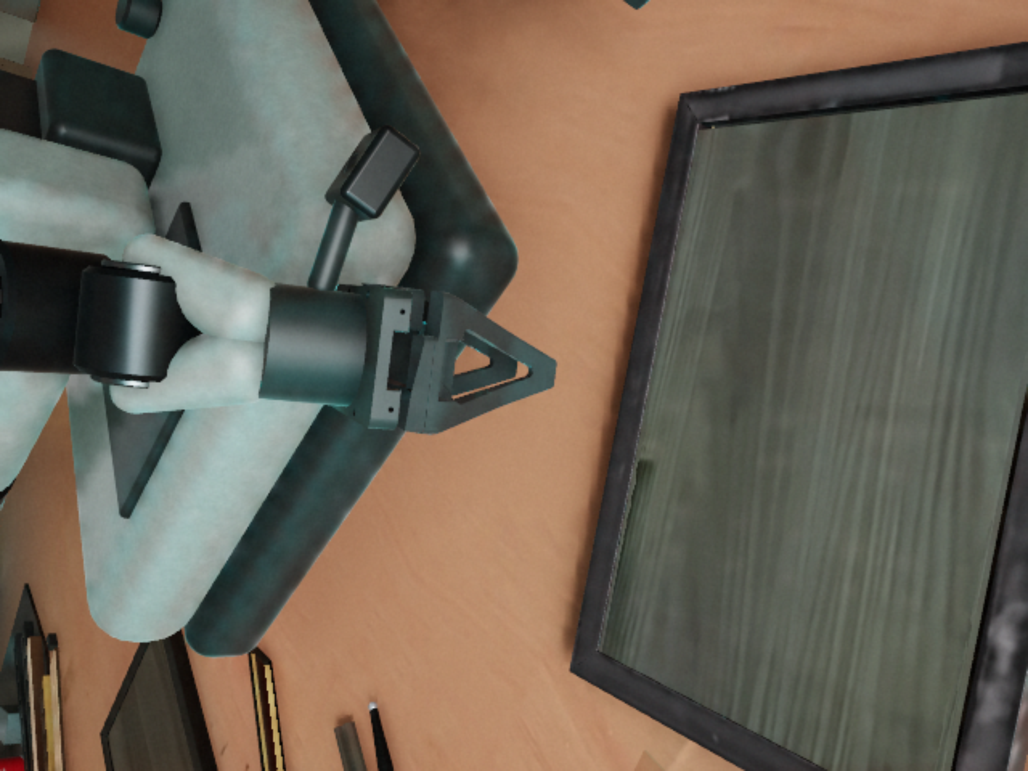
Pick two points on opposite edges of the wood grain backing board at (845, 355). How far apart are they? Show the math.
Real span ≈ 31.4 cm
Endpoints: (772, 741), (893, 109)
Apparent span = √((893 - 772)² + (741 - 109)²) = 643 px
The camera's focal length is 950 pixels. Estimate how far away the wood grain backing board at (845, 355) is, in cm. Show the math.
Depth = focal length × real span / apparent span = 950 × 31.4 / 643 = 46.4 cm
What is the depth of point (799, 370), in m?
0.483
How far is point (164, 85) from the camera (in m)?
0.809
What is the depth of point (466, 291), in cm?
61.6
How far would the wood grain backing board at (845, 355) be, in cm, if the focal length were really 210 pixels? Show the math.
Depth = focal length × real span / apparent span = 210 × 31.4 / 643 = 10.3 cm
